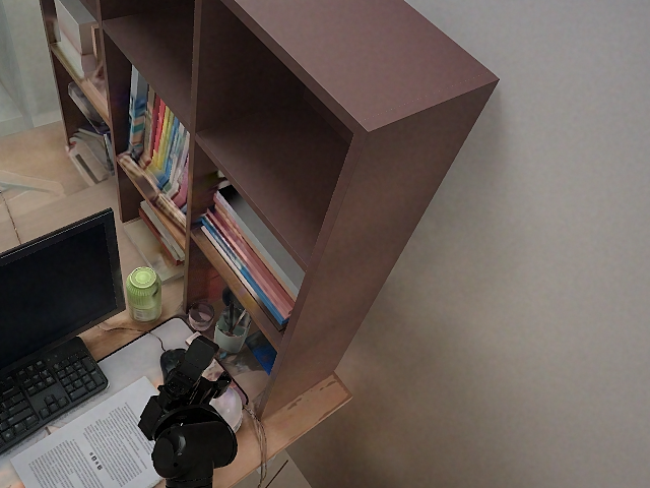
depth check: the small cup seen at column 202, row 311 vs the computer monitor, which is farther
small cup
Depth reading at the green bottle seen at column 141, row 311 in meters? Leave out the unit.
1.31
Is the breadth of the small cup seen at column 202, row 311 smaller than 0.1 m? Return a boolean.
True
